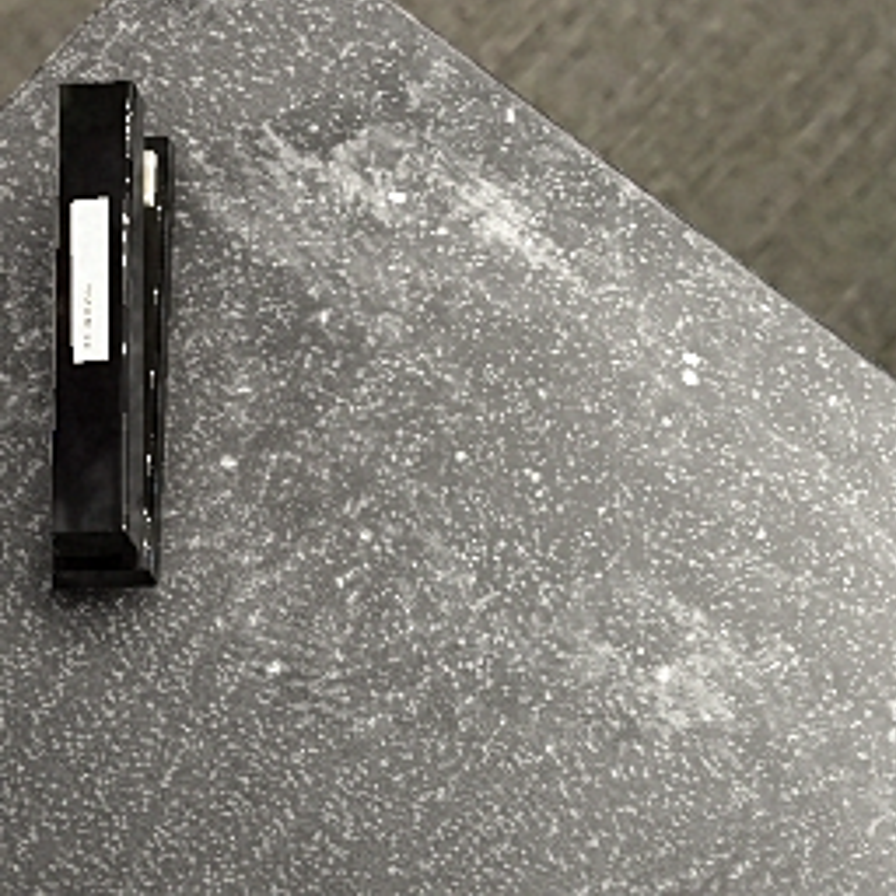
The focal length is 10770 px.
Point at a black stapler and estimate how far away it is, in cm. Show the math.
Pixel: (127, 477)
Edges: (106, 587), (117, 80)
Size in pixels = √((117 - 106)² + (587 - 80)²) = 507 px
Actual size ≈ 17.2 cm
Distance from the camera = focal length × actual size / size in pixels = 10770 × 17.2 / 507 = 365.4 cm
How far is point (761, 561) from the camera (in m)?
3.603
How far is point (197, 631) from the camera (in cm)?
360.1
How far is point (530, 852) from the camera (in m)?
3.557
